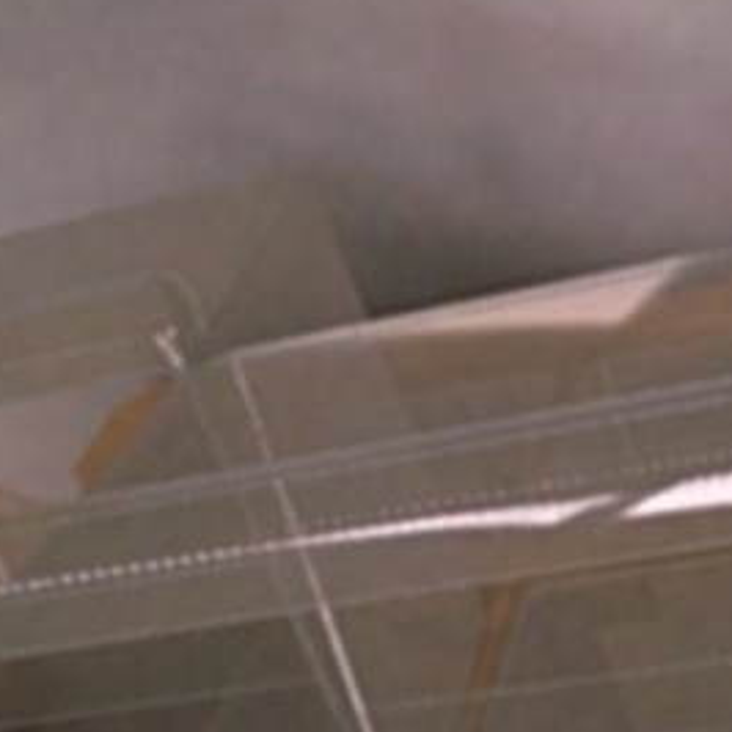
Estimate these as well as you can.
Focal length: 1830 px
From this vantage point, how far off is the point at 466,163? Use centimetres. Approximately 48.1 cm.
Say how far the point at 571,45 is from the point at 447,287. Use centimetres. ~8.1 cm
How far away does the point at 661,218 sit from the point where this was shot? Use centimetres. 47.6 cm from the camera.
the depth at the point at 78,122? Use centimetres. Its depth is about 50.3 cm.
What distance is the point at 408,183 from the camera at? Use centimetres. 48.8 cm.
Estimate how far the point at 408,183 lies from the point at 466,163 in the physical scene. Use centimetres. I get 1.7 cm.
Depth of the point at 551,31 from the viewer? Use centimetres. It's about 45.6 cm away.
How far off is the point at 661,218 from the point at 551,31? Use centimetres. Estimated: 5.9 cm.
